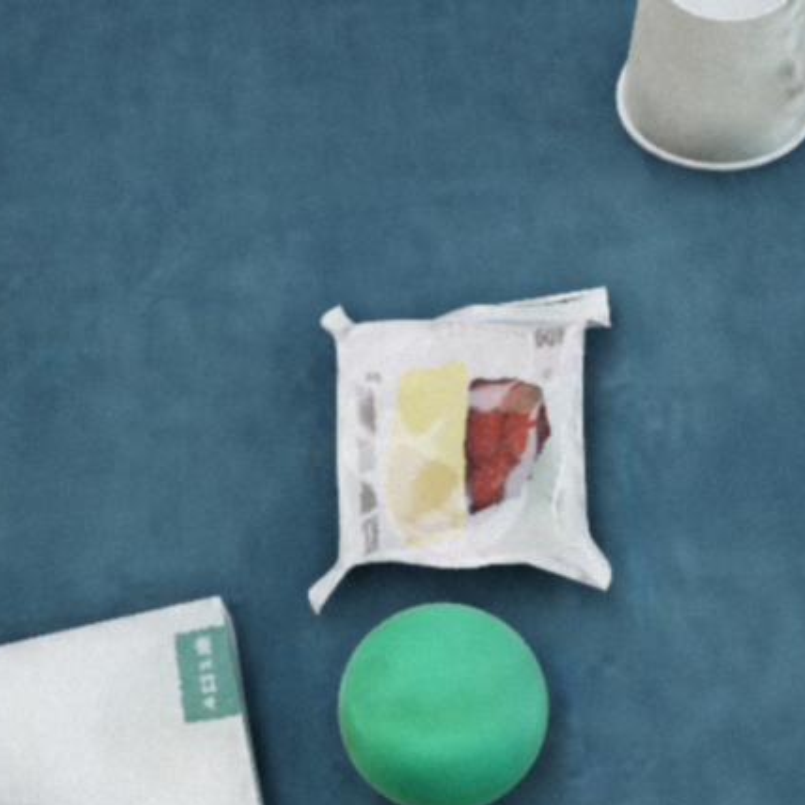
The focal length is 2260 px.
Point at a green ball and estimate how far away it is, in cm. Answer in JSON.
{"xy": [433, 725], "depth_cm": 64.5}
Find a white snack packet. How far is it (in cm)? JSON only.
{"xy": [412, 427], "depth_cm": 71.8}
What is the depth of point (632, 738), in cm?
70.0
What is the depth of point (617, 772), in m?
0.695
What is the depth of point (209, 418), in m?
0.753
